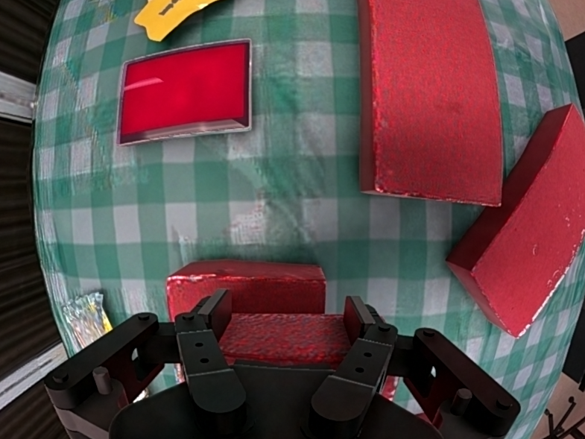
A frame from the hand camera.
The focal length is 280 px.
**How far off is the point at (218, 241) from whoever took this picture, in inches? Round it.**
9 in.

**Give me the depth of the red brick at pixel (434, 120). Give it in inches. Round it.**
7 in or so.

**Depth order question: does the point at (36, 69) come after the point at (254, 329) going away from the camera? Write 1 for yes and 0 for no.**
1

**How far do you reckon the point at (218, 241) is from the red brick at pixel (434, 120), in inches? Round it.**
~8 in

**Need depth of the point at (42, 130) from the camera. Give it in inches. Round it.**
9 in, roughly.

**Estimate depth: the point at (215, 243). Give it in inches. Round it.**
Looks like 9 in.

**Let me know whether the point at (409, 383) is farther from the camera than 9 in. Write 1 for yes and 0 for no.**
0

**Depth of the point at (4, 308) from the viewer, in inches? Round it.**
That's 11 in.

